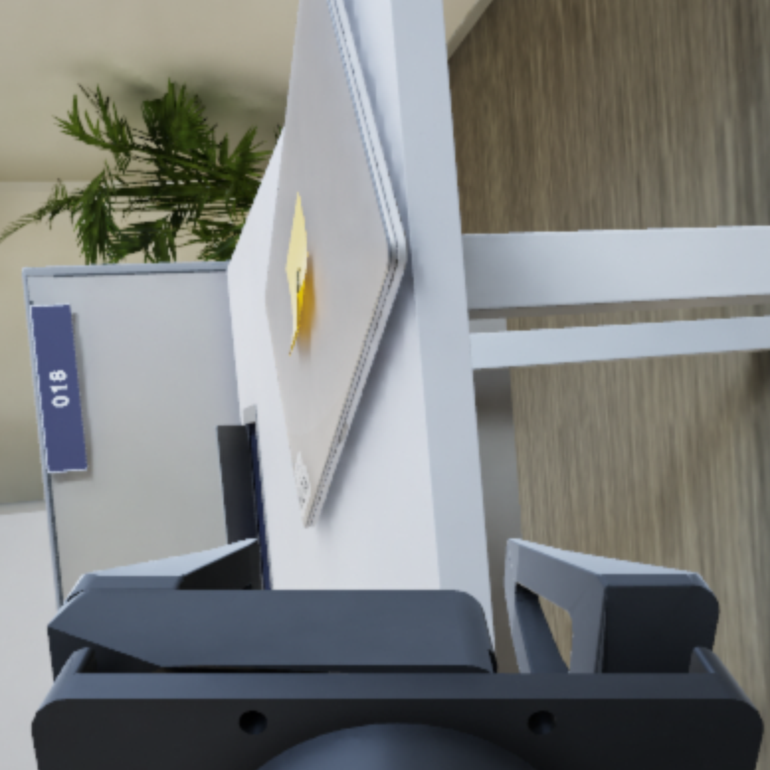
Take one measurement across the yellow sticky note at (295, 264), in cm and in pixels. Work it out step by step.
Actual span ≈ 8.6 cm
Edge pixels: (295, 206), (295, 340)
Span in the image = 340 − 206 = 134 px
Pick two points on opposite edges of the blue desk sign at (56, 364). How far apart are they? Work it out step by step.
Actual span ≈ 22.1 cm
Edge pixels: (50, 305), (67, 471)
Span in the image = √((67 − 50)² + (471 − 305)²) = 167 px
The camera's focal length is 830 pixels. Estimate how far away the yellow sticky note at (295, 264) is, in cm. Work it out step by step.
Distance from the camera = focal length × actual span / span in the image = 830 × 8.6 / 134 = 53.3 cm
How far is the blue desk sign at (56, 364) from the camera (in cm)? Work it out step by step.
Distance from the camera = focal length × actual span / span in the image = 830 × 22.1 / 167 = 109.8 cm
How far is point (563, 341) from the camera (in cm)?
119.3
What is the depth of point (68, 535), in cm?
112.4
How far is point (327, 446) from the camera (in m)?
0.52
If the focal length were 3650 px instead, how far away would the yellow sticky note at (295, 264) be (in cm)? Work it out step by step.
Distance from the camera = focal length × actual span / span in the image = 3650 × 8.6 / 134 = 234.3 cm
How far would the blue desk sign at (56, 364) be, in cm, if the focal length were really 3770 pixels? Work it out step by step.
Distance from the camera = focal length × actual span / span in the image = 3770 × 22.1 / 167 = 498.9 cm
